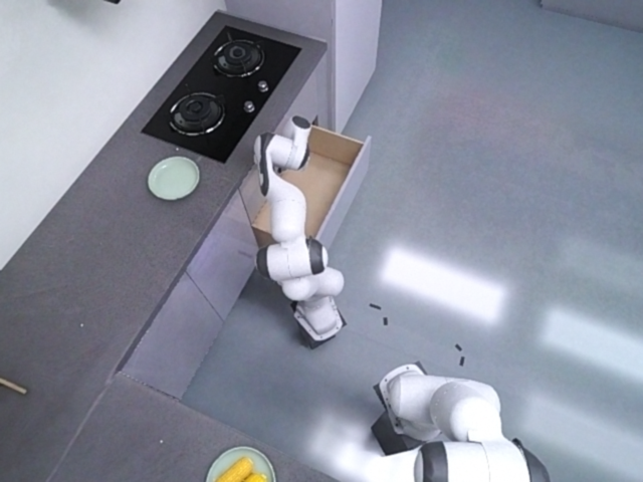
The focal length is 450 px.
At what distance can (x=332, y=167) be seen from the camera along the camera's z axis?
264.6cm

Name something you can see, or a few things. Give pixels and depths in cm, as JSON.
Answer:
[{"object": "cabinet door", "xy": [227, 277], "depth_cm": 210.1}, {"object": "hob pan support", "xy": [167, 115], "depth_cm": 188.5}, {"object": "green plate", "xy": [163, 183], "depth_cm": 179.5}]

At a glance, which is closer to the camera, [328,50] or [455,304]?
[328,50]

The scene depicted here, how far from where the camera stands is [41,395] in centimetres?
144.6

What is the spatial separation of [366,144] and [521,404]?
1.496 m

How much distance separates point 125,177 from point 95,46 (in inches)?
19.11

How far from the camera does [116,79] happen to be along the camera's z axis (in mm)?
1822

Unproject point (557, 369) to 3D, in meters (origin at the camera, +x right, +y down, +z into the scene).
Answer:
(1.168, 0.635, 2.251)

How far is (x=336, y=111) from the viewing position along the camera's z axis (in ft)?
8.591

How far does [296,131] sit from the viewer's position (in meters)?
1.523

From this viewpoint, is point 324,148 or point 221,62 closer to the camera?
point 221,62

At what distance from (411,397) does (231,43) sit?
1.785 meters

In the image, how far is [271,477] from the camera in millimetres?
1313

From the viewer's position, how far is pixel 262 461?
1.336m

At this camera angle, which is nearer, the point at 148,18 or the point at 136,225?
the point at 136,225

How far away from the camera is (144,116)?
1958mm

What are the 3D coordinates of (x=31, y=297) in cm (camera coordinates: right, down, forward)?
(-102.0, 20.0, 159.7)

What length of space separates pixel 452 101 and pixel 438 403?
2575mm
